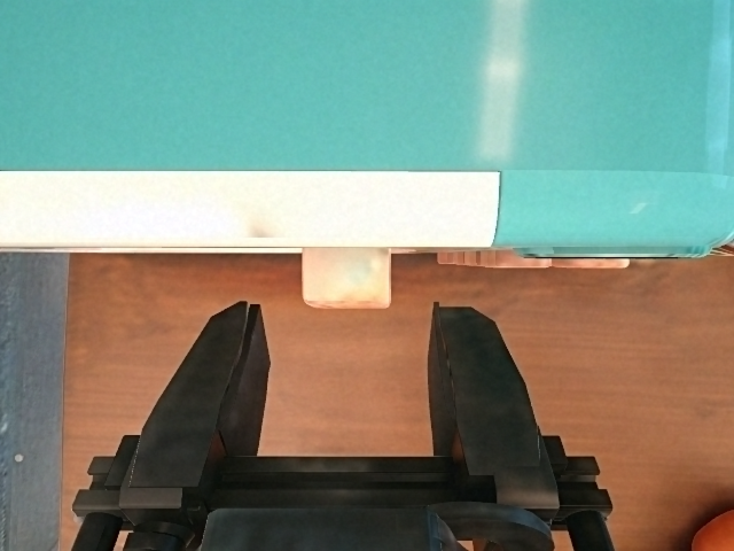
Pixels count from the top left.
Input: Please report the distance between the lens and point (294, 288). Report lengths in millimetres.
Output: 235 millimetres
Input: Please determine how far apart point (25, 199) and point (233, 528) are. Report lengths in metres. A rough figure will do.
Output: 0.06 metres
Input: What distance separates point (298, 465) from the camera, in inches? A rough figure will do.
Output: 4 inches
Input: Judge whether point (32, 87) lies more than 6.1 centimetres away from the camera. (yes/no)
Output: yes
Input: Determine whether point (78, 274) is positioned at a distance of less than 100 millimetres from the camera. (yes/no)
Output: no
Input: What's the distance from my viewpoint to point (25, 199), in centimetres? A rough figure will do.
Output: 8 centimetres
